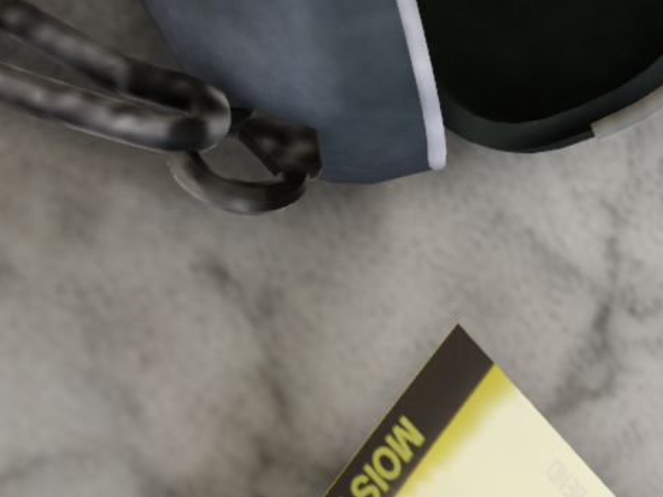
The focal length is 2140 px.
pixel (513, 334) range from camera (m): 0.29
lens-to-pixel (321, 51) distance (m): 0.24
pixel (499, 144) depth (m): 0.28
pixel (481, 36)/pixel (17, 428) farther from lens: pixel (481, 36)
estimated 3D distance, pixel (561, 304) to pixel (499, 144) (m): 0.03
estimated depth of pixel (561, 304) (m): 0.30
